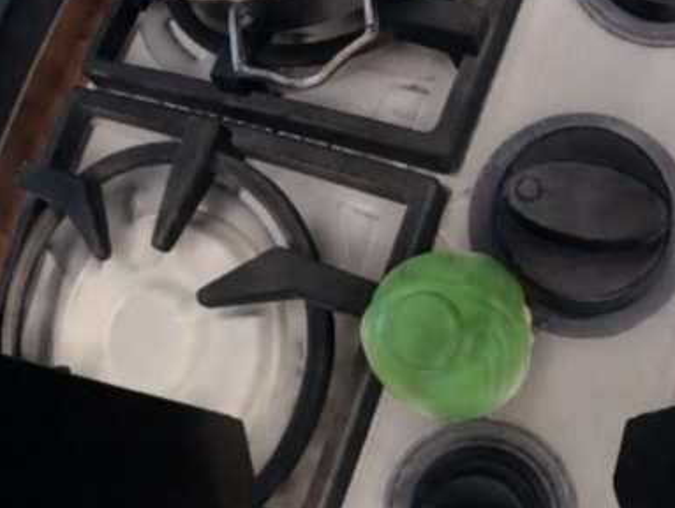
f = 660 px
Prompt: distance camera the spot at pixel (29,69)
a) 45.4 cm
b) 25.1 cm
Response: b) 25.1 cm

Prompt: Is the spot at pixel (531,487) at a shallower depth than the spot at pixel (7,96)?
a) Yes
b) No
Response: a) Yes

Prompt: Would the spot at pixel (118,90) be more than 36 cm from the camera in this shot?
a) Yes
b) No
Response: b) No

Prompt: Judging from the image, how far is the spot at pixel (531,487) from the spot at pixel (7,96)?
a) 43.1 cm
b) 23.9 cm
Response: b) 23.9 cm

